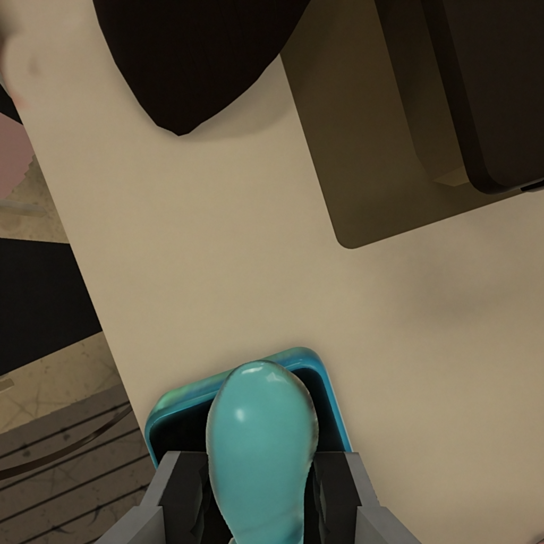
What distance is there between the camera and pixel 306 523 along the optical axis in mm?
93

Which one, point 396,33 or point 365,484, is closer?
point 365,484

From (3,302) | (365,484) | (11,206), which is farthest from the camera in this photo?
(11,206)

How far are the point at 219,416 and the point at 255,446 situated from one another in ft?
0.048

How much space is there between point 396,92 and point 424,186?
4.3 centimetres

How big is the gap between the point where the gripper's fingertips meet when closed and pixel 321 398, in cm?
3.1

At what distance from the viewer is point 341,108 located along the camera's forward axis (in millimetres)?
99

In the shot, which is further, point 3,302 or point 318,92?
point 3,302

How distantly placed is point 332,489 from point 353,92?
145 mm

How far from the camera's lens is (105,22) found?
73mm

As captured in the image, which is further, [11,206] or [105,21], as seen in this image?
[11,206]

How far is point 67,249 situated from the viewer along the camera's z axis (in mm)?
332

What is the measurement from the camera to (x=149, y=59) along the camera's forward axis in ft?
0.252

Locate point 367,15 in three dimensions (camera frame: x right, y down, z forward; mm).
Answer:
(41, -110, 98)

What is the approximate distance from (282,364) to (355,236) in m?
0.064

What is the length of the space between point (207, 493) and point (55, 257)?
37.2 centimetres

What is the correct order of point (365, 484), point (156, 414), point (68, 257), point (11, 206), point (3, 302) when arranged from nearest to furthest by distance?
1. point (365, 484)
2. point (156, 414)
3. point (3, 302)
4. point (68, 257)
5. point (11, 206)

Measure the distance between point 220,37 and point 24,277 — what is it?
0.337 m

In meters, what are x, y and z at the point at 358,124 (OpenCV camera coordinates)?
(0.038, -0.065, 0.100)

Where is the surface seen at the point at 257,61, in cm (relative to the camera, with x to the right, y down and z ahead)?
(-0.5, -7.5, 8.1)

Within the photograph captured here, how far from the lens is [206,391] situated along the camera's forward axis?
90 millimetres

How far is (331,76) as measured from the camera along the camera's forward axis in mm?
99

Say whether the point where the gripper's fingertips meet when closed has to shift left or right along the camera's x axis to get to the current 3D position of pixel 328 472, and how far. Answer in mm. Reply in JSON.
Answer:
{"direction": "right", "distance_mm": 20}

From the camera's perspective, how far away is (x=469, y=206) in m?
0.104

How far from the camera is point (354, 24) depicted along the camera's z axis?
0.321 feet

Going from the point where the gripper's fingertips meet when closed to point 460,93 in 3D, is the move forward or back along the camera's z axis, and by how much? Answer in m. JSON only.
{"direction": "back", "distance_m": 0.040}

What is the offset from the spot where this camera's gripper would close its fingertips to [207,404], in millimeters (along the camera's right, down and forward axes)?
(-22, -15, 9)
